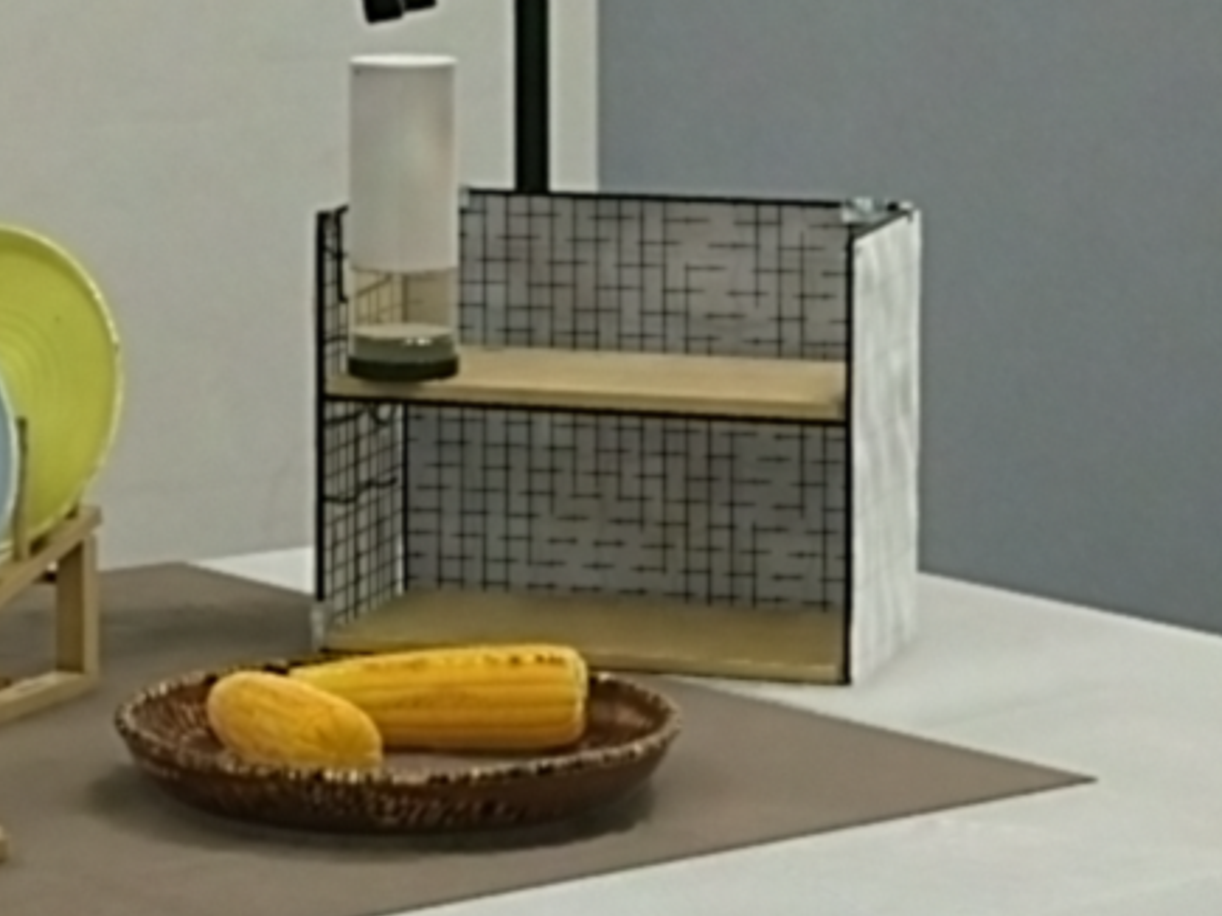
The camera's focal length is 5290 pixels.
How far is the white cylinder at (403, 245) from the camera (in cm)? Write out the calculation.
Actual size ≈ 18.2 cm
Endpoints: (403, 56), (403, 381)
Size in pixels = 381 - 56 = 325 px
Distance = focal length × actual size / size in pixels = 5290 × 18.2 / 325 = 296.2 cm
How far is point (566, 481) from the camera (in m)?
3.105
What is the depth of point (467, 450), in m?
3.121
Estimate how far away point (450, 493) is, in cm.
312.7
